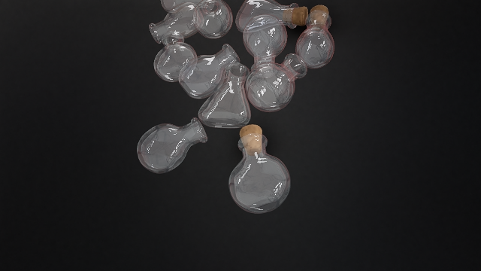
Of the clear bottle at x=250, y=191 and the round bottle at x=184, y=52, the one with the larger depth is the round bottle.
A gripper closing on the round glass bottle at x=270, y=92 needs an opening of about seventeen millimetres.
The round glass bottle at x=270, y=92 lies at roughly one hundred twenty-five millimetres from the camera.
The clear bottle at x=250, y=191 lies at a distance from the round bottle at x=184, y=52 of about seventy-seven millimetres.
